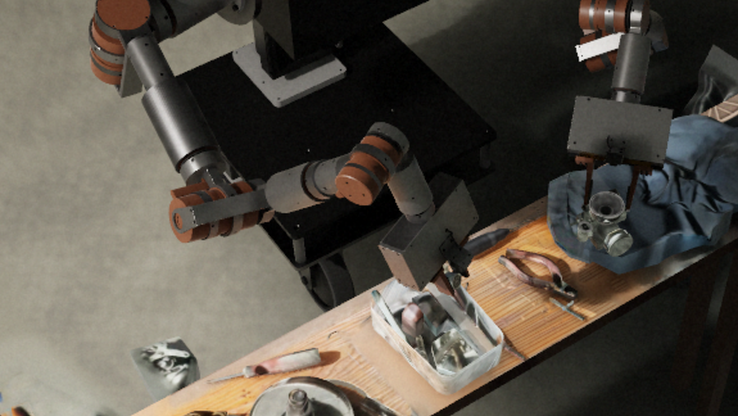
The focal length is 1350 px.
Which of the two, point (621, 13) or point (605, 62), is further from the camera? point (605, 62)
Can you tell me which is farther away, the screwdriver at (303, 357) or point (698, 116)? point (698, 116)
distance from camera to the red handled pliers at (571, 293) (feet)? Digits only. 6.7
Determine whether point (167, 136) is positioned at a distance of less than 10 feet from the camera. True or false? True
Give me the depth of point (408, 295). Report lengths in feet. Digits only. 6.8
